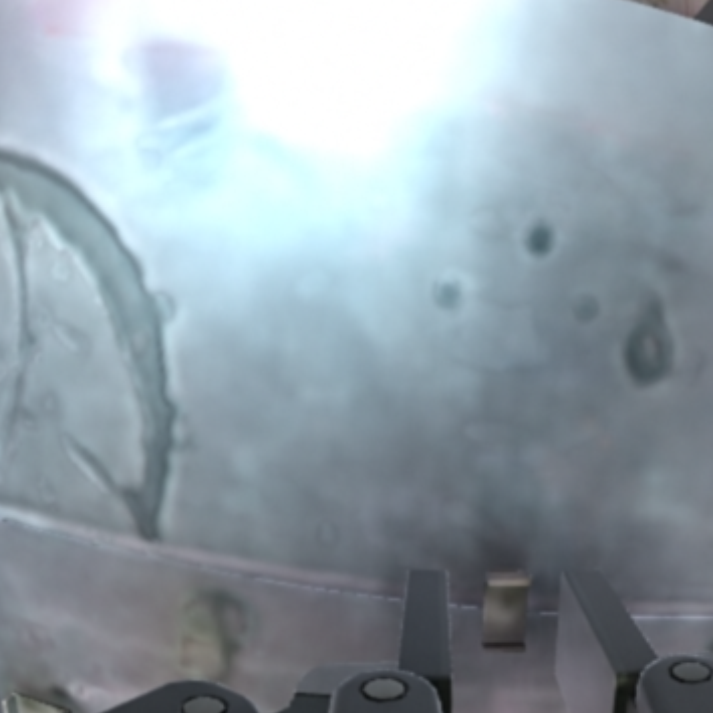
the surface at (637, 558)–the surface at (530, 595) distance:
2.2 centimeters.
the surface at (438, 454)–the surface at (57, 446) distance:
7.6 centimeters.
the surface at (575, 645)–the surface at (357, 627) distance:
4.4 centimeters.
estimated depth of the surface at (409, 319):
11.7 centimeters.
the surface at (57, 446) distance to camera:
12.6 centimeters.
